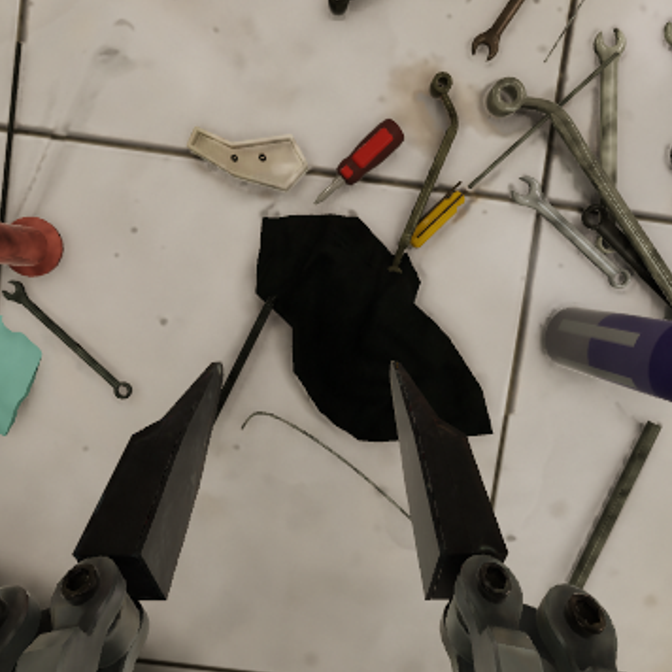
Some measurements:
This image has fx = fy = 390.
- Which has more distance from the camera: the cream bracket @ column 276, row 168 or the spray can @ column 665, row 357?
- the cream bracket
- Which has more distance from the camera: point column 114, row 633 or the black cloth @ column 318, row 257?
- the black cloth @ column 318, row 257
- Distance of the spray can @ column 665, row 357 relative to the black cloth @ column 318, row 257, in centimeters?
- approx. 20.6 centimeters
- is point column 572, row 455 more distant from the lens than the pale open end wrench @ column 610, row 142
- yes
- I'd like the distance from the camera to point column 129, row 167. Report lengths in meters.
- approx. 0.265 meters
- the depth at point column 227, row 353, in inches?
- approx. 11.4 inches
